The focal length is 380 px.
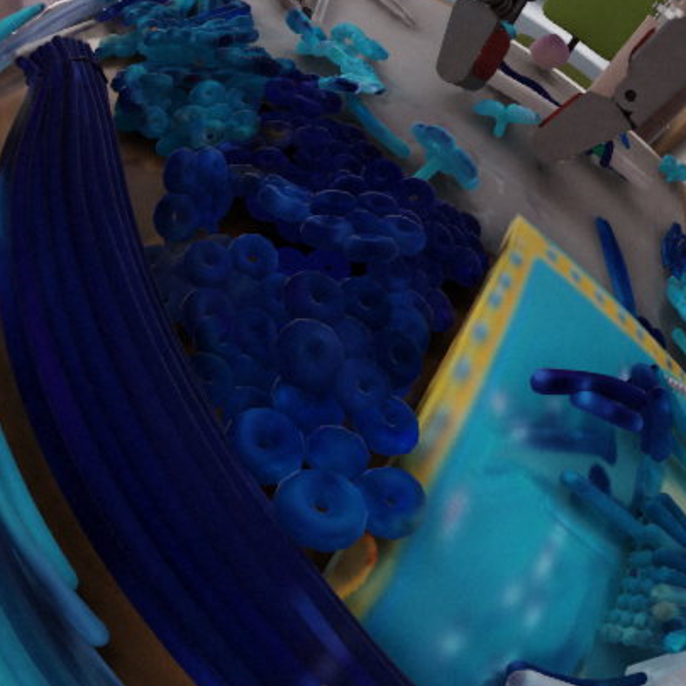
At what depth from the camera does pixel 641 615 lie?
0.207 feet

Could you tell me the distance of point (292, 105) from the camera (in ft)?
0.42

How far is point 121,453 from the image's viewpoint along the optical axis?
0.156 feet

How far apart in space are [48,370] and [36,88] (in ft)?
0.45

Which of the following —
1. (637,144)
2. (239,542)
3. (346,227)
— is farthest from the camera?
(637,144)

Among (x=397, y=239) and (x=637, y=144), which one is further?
(x=637, y=144)

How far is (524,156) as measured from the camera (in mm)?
175

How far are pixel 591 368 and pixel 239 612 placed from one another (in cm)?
12.2

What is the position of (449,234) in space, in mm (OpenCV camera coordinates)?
(35, -36, 119)

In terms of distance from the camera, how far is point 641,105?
4.27 inches

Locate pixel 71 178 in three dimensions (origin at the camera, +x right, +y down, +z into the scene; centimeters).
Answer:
(-6.7, -3.7, 7.0)

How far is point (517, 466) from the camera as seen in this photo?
8.9 cm

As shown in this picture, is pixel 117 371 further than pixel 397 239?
No

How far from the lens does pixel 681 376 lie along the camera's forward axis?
0.405ft

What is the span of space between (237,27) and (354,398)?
17.6 centimetres

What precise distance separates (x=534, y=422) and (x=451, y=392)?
0.091ft

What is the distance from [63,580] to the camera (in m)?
0.05

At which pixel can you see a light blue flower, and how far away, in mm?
(436, 143), 123 mm
